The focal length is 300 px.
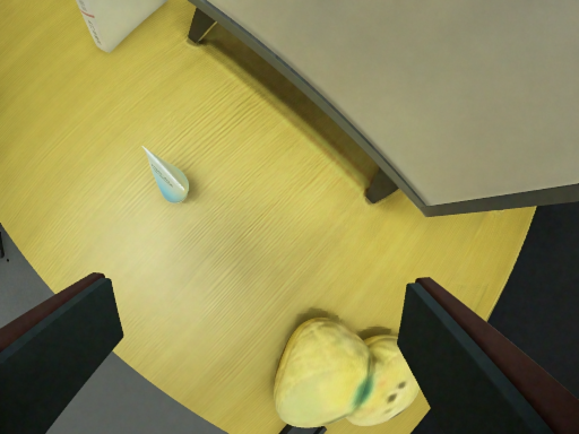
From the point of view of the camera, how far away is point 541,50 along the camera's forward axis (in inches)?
3.83

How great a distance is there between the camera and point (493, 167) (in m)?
0.187

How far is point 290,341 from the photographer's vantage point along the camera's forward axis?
0.352 m

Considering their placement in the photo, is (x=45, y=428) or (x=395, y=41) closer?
(x=45, y=428)

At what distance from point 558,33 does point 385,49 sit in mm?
115

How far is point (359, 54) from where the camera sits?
19.5 cm

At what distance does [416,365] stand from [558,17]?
0.161 m

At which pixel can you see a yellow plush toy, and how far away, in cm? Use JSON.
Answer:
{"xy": [351, 378], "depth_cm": 30.8}

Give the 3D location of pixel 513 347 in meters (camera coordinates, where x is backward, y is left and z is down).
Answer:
(-0.038, -0.038, 0.022)

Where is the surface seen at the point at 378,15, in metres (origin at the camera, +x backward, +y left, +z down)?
(-0.154, -0.056, -0.128)

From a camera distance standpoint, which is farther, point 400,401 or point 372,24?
point 400,401

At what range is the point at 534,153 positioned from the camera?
148 millimetres

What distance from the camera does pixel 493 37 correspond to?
0.374 feet

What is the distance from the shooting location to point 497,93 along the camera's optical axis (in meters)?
0.140

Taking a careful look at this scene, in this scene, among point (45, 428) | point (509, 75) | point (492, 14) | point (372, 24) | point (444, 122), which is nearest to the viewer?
point (45, 428)

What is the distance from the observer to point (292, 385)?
299 mm

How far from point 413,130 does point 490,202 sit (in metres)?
0.092

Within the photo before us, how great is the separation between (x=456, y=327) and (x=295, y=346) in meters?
0.309
